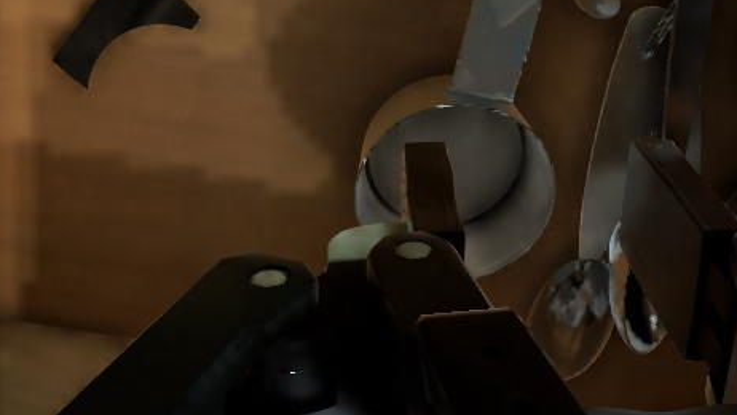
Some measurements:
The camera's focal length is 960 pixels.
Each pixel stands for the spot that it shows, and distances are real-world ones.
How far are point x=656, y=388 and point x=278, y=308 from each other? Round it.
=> 26 centimetres
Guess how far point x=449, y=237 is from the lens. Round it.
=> 13 centimetres
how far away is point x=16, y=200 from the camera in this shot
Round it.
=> 30 centimetres
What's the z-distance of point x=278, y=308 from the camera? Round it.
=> 11 centimetres
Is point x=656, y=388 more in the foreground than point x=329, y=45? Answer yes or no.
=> no
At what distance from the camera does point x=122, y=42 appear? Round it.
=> 28 centimetres
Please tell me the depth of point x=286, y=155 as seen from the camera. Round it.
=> 30 centimetres
